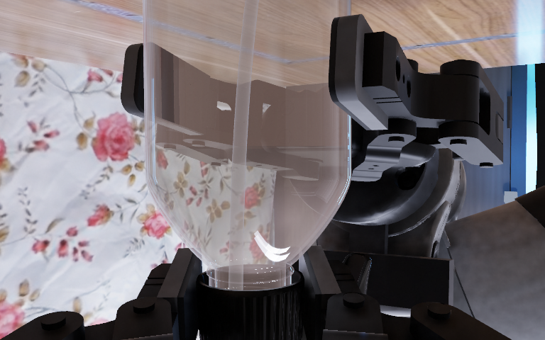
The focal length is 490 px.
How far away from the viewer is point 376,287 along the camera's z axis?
24.9 centimetres

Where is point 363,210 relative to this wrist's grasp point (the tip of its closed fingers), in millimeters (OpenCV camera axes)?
(50, -16, 81)

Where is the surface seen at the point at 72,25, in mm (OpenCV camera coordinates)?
(-211, -152, 515)

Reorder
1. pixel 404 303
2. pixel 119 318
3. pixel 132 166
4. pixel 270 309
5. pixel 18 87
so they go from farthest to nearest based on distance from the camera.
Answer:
pixel 132 166 > pixel 18 87 > pixel 404 303 > pixel 270 309 > pixel 119 318

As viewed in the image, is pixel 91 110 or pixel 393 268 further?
pixel 91 110

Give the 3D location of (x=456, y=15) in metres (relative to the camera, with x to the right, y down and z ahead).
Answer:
(0.182, -0.153, 0.483)

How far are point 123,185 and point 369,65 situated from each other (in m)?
0.761

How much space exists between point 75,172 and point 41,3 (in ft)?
1.217

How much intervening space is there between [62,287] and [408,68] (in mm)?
747

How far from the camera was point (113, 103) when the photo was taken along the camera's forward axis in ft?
2.646

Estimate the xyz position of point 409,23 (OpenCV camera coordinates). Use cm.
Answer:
(14.4, -15.4, 51.0)

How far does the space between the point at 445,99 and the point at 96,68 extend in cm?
72.8

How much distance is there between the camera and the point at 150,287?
0.438 feet

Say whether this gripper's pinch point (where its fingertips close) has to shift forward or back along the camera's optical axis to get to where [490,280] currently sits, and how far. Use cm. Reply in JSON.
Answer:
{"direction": "forward", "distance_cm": 14.3}

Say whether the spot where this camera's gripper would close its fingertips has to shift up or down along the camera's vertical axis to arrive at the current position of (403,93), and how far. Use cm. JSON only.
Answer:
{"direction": "up", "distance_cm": 5.6}

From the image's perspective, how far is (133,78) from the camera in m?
0.145

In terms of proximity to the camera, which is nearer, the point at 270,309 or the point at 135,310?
the point at 135,310

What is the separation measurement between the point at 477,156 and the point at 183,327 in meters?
0.121

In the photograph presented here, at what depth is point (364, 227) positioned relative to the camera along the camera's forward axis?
10.73 inches

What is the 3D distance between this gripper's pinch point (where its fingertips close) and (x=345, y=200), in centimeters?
9.8

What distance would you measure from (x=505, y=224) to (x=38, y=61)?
64.7 cm

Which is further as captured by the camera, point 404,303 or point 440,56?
point 440,56

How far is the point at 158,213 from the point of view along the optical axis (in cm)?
89.5

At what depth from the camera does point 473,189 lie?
192.5 cm

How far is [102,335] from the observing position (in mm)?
110

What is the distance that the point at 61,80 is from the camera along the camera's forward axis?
723 millimetres

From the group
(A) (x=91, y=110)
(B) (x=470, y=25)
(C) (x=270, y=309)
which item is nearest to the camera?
(C) (x=270, y=309)
